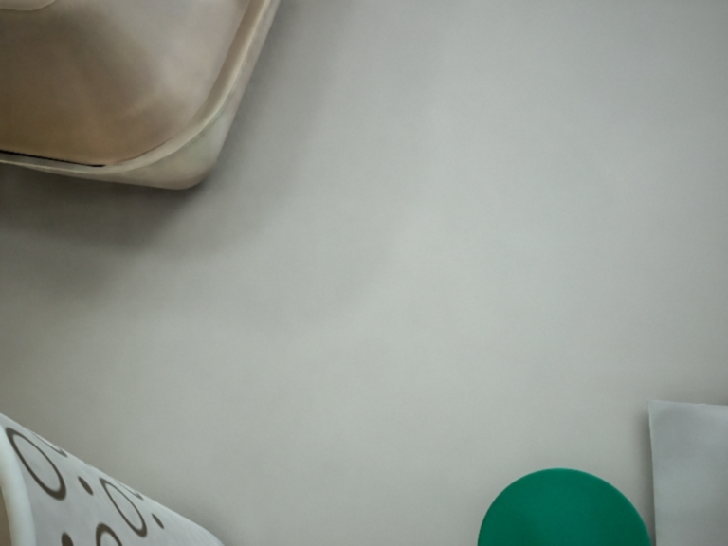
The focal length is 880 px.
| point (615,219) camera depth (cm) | 22.7 |
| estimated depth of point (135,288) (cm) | 25.5 |
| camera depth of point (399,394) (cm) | 22.4 |
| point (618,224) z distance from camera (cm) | 22.6 |
